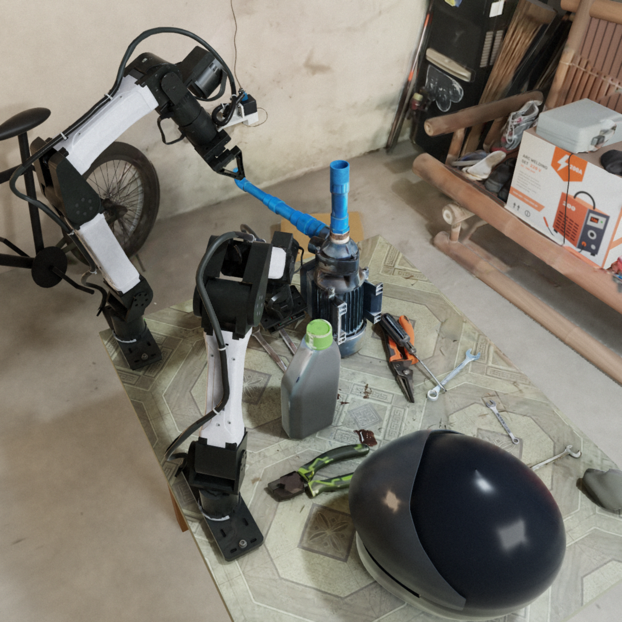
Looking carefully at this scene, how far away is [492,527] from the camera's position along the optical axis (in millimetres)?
817

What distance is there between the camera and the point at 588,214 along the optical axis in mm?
2174

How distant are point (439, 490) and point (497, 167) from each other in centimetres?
207.9

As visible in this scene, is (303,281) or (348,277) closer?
(348,277)

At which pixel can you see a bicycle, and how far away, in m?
[124,154], 2.610 m

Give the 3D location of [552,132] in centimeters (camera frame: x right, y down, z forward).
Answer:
(80.8, -59.5, 216.1)

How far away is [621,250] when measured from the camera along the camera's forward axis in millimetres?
2223

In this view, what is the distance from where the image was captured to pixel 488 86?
284.4cm

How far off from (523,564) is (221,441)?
0.457m

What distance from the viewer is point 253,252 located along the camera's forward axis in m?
0.934

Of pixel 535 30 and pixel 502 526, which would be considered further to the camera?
pixel 535 30

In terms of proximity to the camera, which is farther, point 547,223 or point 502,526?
point 547,223

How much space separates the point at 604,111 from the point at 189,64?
5.279 ft

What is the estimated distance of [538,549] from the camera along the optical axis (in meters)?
0.830

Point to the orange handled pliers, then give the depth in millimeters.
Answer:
(404, 372), 1308 millimeters

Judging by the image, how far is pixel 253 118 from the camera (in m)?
1.243

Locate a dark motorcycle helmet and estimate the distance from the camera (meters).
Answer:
[433,496], 0.842 meters

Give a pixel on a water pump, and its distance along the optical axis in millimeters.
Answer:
[336,273], 1224 millimeters

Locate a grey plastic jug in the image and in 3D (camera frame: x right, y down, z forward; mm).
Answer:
(299, 382), at (-20, 120, 1093)

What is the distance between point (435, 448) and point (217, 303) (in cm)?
36.5

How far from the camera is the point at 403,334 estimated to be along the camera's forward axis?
134.4cm

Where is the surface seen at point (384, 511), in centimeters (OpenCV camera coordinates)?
(9.8, 27.0, 86.9)
